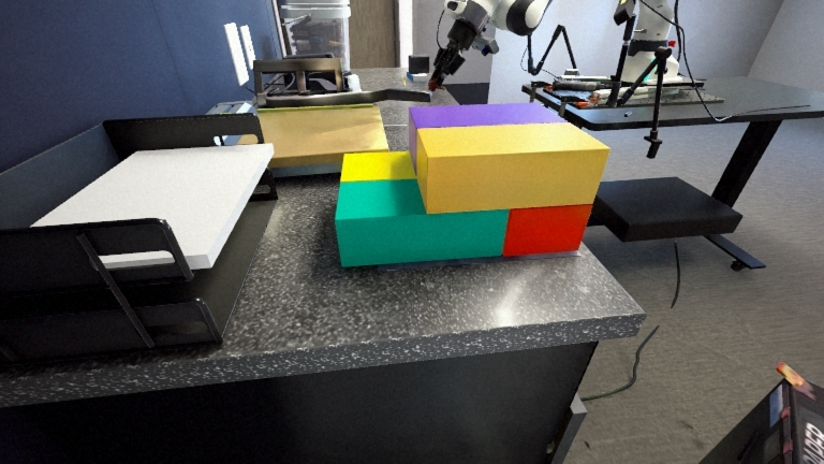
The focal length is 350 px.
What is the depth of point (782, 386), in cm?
65.6
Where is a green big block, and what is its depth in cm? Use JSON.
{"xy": [393, 205], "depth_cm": 39.9}
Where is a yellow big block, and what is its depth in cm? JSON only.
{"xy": [528, 177], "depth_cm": 36.9}
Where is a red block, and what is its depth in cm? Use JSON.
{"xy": [520, 237], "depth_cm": 41.3}
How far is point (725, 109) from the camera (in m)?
1.259
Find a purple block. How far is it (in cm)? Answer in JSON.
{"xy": [435, 119], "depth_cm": 44.7}
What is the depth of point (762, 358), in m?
1.310
